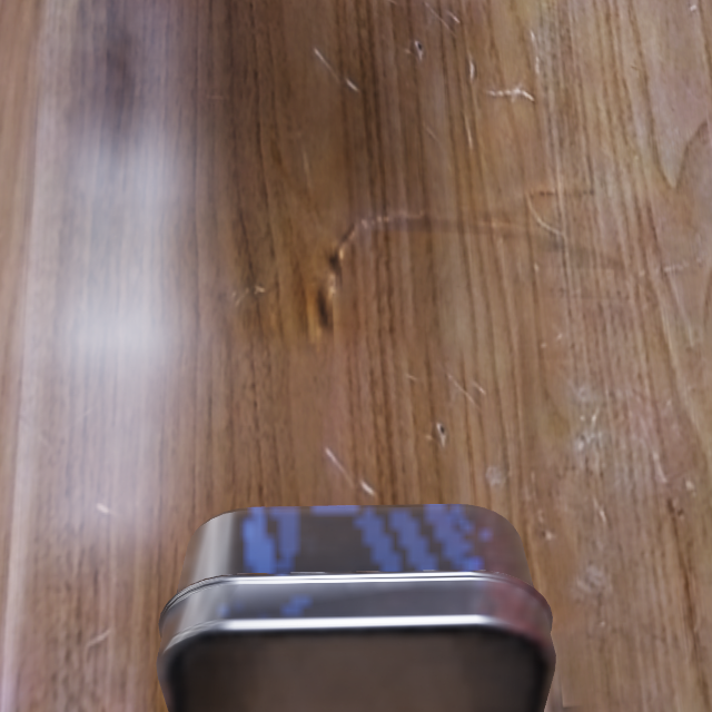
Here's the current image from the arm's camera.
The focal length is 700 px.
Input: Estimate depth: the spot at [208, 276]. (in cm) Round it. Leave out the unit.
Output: 25
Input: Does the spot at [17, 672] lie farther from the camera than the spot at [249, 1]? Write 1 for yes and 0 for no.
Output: 0
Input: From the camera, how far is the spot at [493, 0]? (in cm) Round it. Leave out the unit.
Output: 30
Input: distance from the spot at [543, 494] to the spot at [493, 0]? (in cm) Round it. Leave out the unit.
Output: 21
